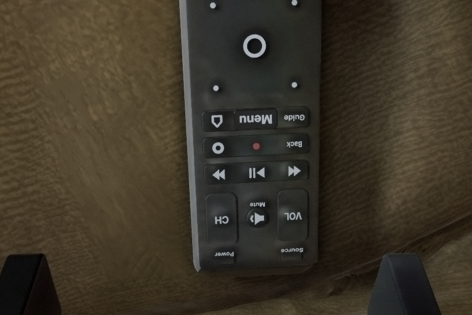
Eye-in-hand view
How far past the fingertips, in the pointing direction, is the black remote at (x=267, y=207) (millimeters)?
~54 millimeters

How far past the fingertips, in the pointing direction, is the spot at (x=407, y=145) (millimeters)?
~81 millimeters

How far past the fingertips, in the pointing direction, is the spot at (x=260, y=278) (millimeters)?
~58 millimeters

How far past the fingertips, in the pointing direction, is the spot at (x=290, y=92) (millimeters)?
~71 millimeters

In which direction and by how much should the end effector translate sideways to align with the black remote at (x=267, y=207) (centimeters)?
Right 1.8 centimeters

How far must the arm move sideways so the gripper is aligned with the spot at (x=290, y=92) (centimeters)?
Right 2.4 centimeters

